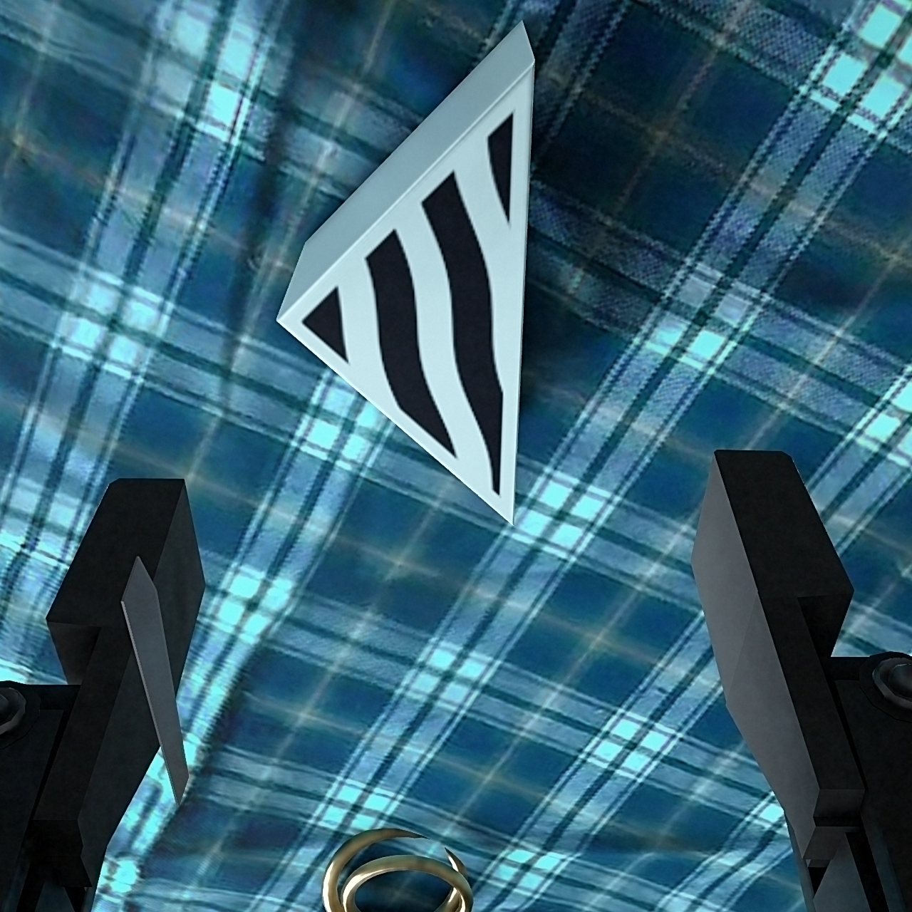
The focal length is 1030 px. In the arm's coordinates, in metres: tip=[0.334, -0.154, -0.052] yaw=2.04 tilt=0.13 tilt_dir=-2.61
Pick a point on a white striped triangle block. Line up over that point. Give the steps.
White striped triangle block: at (441, 261)
Where the gripper would land: (449, 406)
Gap right in the picture ≈ -0.001 m
Gap up in the picture ≈ 0.018 m
Picture right, in the arm's axes = (cos(yaw), sin(yaw)) = (cos(2.04), sin(2.04)) = (-0.452, 0.892)
Picture up, in the arm's axes = (-sin(yaw), cos(yaw)) = (-0.892, -0.452)
Move = gap right * picture right + gap up * picture up = -0.001 * (-0.452, 0.892) + 0.018 * (-0.892, -0.452) = (-0.016, -0.009) m
Target = tip + move = (0.334, -0.154) + (-0.016, -0.009) = (0.318, -0.163) m
Length of the move = sqrt((-0.016)^2 + (-0.009)^2) = 0.018 m
Lined up before the move (within 0.02 m)? 0.018 < 0.02, so yes
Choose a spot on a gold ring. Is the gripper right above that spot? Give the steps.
Gold ring: at (345, 853)
Where the gripper would land: (449, 406)
Gap right in the picture ≈ -0.022 m
Gap up in the picture ≈ -0.113 m
Picture right, in the arm's axes = (cos(yaw), sin(yaw)) = (cos(2.04), sin(2.04)) = (-0.452, 0.892)
Picture up, in the arm's axes = (-sin(yaw), cos(yaw)) = (-0.892, -0.452)
Move = gap right * picture right + gap up * picture up = -0.022 * (-0.452, 0.892) + (-0.113) * (-0.892, -0.452) = (0.111, 0.031) m
Target = tip + move = (0.334, -0.154) + (0.111, 0.031) = (0.445, -0.123) m
Length of the move = sqrt(0.111^2 + 0.031^2) = 0.115 m
Lined up (within 0.02 m)? 0.115 >= 0.02, so no
